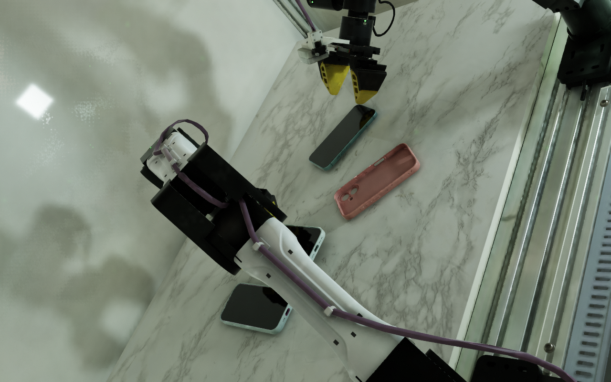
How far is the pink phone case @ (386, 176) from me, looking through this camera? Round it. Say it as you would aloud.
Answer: One hundred one centimetres
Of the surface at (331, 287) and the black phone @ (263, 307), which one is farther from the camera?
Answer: The black phone @ (263, 307)
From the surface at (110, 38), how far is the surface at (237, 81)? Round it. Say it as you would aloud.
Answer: Thirty-two centimetres
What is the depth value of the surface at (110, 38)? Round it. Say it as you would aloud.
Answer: One hundred twenty-two centimetres
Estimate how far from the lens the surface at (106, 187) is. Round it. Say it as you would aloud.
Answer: One hundred twenty centimetres
